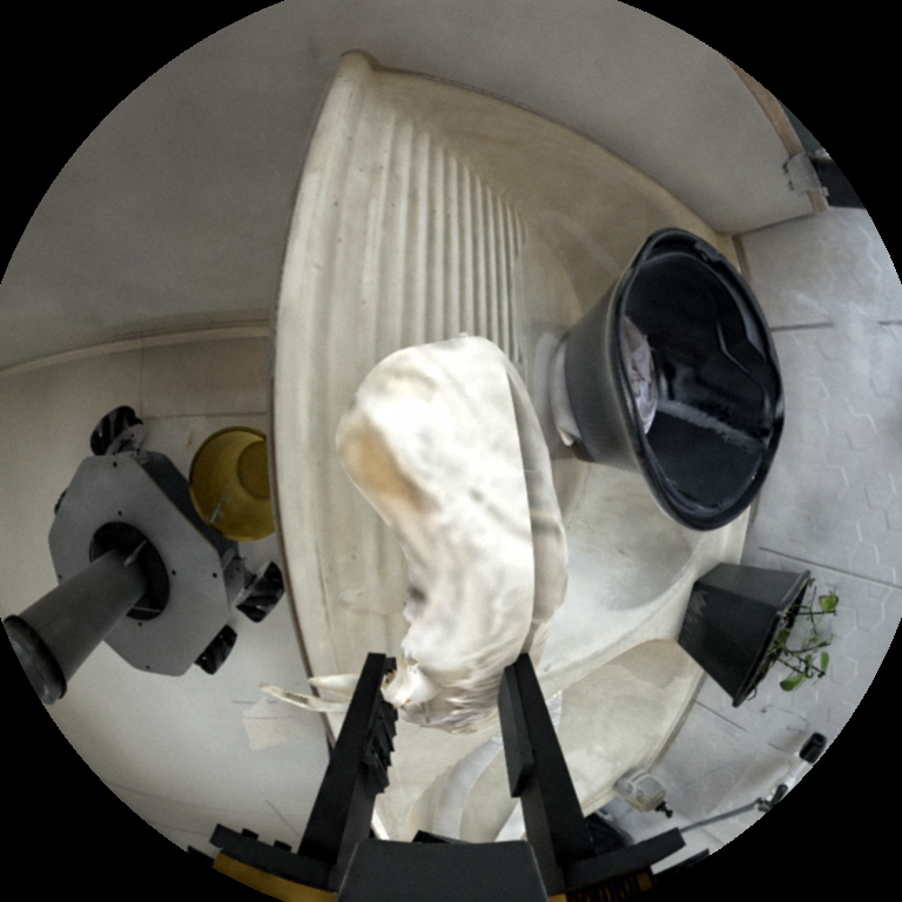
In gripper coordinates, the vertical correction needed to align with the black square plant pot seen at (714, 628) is 14.3 cm down.
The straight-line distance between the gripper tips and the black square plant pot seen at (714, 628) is 36.9 cm.
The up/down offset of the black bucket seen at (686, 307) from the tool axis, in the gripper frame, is 22.2 cm up.
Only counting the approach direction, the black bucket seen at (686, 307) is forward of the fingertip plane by 21.6 cm.
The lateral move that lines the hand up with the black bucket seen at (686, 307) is 26.9 cm to the right.
